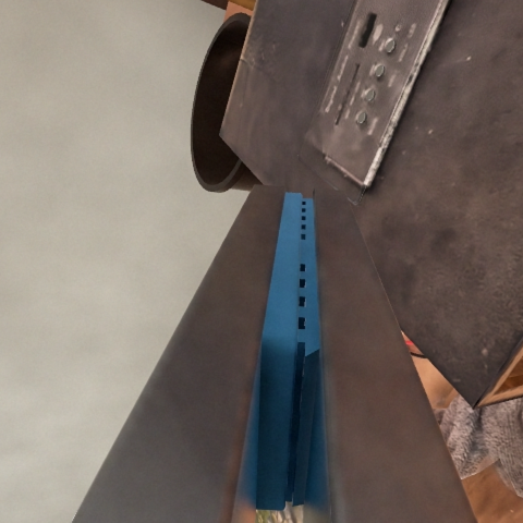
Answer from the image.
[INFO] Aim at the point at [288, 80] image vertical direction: Up
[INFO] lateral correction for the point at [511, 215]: Right
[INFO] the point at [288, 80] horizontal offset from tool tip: Left: 8 millimeters
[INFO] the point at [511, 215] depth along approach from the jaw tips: 47 millimeters
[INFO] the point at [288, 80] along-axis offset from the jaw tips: 183 millimeters
